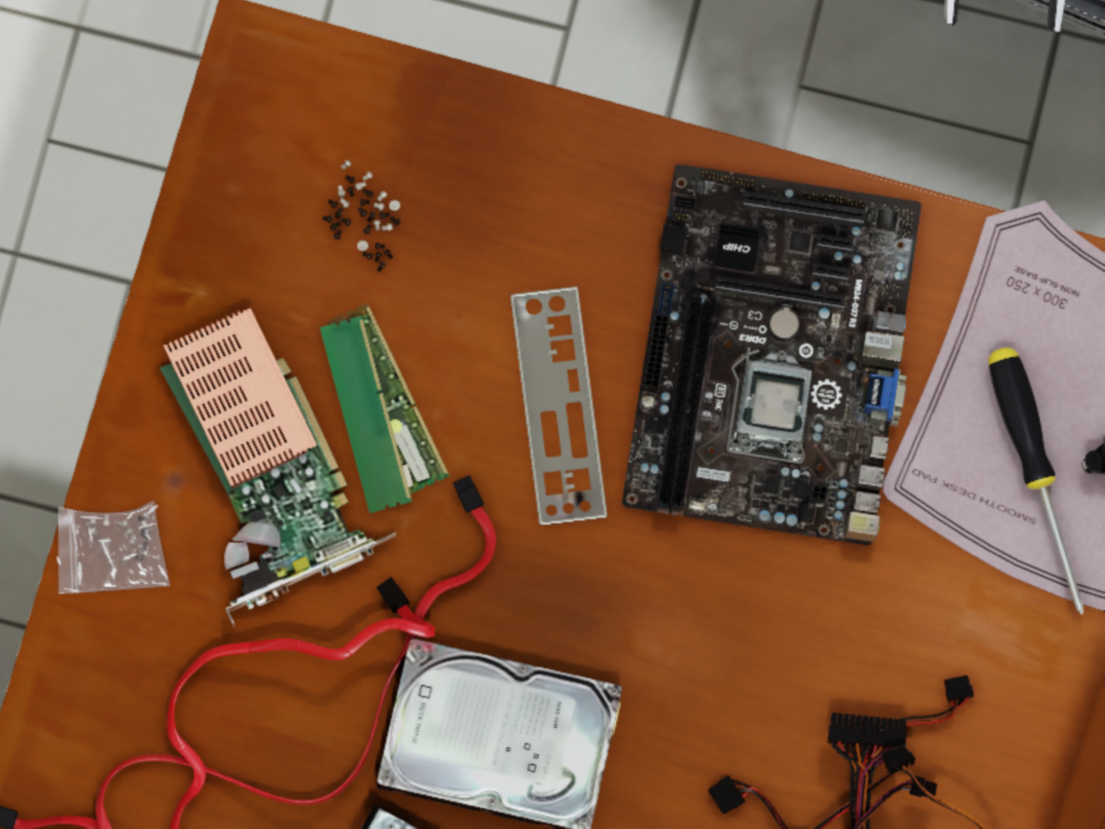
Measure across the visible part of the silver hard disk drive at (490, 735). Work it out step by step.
Real size ≈ 14.5 cm
Opposite edges: (393, 713), (605, 761)
Size in pixels = √((605 - 393)² + (761 - 713)²) = 217 px
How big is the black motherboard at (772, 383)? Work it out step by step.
Real size ≈ 24.1 cm
Opposite edges: (750, 527), (803, 184)
Size in pixels = √((803 - 750)² + (527 - 184)²) = 347 px
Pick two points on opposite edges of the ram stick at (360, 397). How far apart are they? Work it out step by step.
Real size ≈ 13.3 cm
Opposite edges: (340, 321), (390, 507)
Size in pixels = √((390 - 340)² + (507 - 321)²) = 193 px
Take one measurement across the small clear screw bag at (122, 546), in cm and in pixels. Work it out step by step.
Real size ≈ 6.9 cm
Opposite edges: (58, 550), (160, 544)
Size in pixels = √((160 - 58)² + (550 - 544)²) = 102 px
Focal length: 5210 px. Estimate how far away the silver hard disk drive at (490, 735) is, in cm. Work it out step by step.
Distance from the camera = focal length · real size / size in pixels = 5210 · 14.5 / 217 = 348.1 cm
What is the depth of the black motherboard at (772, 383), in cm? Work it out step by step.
Distance from the camera = focal length · real size / size in pixels = 5210 · 24.1 / 347 = 361.8 cm
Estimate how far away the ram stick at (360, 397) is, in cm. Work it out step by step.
Distance from the camera = focal length · real size / size in pixels = 5210 · 13.3 / 193 = 359.0 cm
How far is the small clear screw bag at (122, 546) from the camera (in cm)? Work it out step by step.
Distance from the camera = focal length · real size / size in pixels = 5210 · 6.9 / 102 = 352.4 cm
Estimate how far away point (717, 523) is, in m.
3.543
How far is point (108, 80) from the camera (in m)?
4.379
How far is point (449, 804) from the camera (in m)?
3.502
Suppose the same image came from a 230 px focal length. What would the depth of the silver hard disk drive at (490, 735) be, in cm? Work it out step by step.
Distance from the camera = focal length · real size / size in pixels = 230 · 14.5 / 217 = 15.4 cm
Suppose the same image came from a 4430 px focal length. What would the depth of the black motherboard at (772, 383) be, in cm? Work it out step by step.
Distance from the camera = focal length · real size / size in pixels = 4430 · 24.1 / 347 = 307.7 cm
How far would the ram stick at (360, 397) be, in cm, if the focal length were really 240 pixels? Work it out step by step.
Distance from the camera = focal length · real size / size in pixels = 240 · 13.3 / 193 = 16.5 cm
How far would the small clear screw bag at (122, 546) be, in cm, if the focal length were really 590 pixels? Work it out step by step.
Distance from the camera = focal length · real size / size in pixels = 590 · 6.9 / 102 = 39.9 cm
